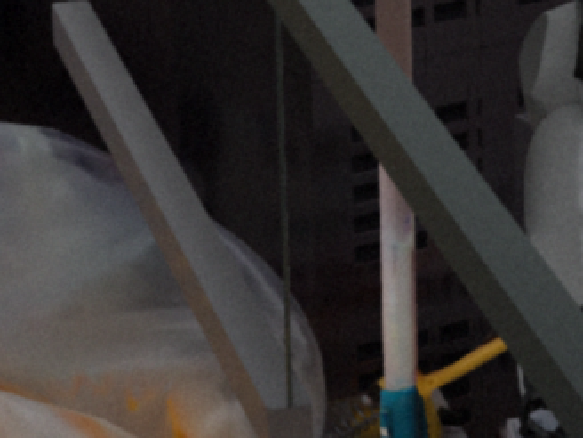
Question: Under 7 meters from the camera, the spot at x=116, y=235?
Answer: yes

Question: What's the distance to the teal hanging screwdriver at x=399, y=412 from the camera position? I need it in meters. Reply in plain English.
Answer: In camera coordinates, the teal hanging screwdriver at x=399, y=412 has a depth of 3.60 meters.

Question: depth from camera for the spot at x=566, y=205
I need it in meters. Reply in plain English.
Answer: In this image, the depth of the spot at x=566, y=205 is roughly 3.85 meters.

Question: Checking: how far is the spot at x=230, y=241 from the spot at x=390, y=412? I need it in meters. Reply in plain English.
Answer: Measured point to point, the spot at x=230, y=241 and the spot at x=390, y=412 are 0.52 meters apart.

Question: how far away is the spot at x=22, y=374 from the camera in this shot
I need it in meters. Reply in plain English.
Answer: The z-distance from the camera to the spot at x=22, y=374 is 4.19 meters.

